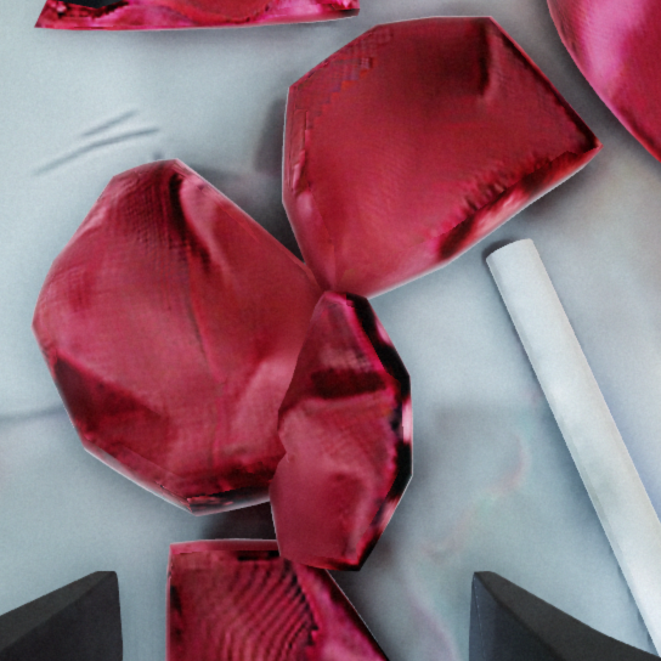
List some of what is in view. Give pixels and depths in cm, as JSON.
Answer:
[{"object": "long white rod", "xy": [527, 295], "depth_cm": 14.0}]

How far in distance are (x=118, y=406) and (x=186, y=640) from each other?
0.109 ft

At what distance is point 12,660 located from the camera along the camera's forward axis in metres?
0.085

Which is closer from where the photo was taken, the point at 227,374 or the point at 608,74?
the point at 227,374

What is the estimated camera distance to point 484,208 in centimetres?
13.8

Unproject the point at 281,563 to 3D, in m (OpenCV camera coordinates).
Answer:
(-0.007, 0.032, 0.129)

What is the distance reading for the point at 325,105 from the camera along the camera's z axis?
0.142 meters

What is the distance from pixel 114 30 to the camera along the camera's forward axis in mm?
155

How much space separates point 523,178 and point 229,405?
56 mm

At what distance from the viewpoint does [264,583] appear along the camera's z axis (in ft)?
0.421

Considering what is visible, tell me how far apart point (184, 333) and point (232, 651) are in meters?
0.044

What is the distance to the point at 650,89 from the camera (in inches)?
5.65

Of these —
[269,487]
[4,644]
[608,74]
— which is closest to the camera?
[4,644]

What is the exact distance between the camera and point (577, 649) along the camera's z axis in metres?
0.084

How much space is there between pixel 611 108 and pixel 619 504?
0.213 ft

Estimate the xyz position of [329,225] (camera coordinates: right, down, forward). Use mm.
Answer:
(0, -15, 134)

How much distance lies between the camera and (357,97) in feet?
0.467
